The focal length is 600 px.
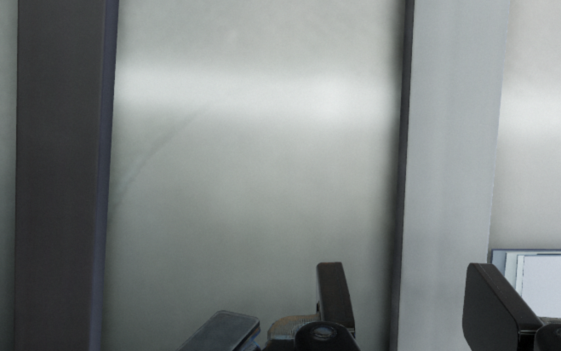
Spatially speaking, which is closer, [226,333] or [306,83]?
[226,333]

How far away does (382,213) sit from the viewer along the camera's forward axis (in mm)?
200

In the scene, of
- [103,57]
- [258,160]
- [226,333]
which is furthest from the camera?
[258,160]

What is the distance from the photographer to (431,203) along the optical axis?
0.18 m

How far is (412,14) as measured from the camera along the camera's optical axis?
0.565ft

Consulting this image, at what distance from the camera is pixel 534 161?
0.20 m

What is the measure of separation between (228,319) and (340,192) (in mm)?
89

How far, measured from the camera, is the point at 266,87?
0.624 ft

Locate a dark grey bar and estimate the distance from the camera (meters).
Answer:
(60, 25), 0.172 meters

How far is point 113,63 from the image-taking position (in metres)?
0.18

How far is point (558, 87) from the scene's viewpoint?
189mm

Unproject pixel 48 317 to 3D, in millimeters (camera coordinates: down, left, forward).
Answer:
(46, 76, 195)

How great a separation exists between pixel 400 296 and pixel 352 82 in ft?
0.23

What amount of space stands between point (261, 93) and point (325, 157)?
0.03 metres

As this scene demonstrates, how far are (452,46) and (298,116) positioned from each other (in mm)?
50

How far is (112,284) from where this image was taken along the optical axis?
20.7 centimetres

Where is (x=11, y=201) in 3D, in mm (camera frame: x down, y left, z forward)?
(9, 90, 200)

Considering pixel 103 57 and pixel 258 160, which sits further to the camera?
pixel 258 160
